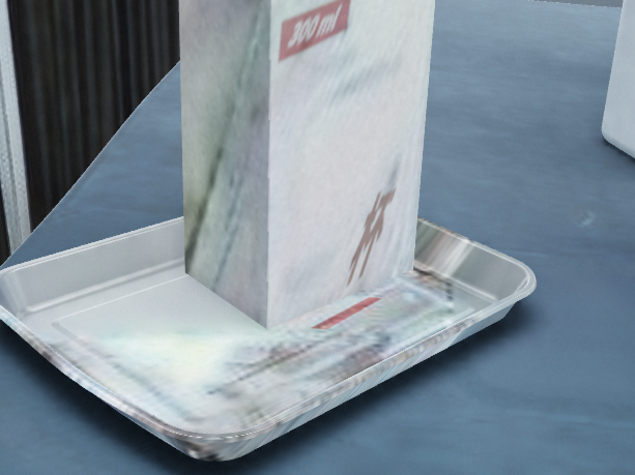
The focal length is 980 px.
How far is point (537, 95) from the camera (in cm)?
90.7
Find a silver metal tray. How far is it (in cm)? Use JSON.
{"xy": [135, 334], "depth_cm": 51.4}
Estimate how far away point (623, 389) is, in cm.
49.8
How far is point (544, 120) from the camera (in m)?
0.848
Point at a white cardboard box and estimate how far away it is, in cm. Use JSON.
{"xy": [295, 49], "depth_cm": 46.1}
